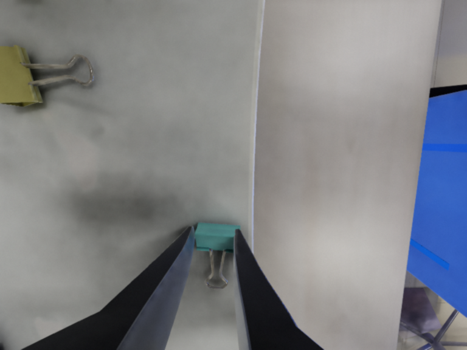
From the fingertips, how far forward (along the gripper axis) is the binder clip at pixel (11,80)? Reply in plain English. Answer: Along where the gripper points, the separation between its tips and the binder clip at pixel (11,80) is 16mm.
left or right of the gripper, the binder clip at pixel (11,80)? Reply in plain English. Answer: To grasp the binder clip at pixel (11,80), the jaws have to slide left.
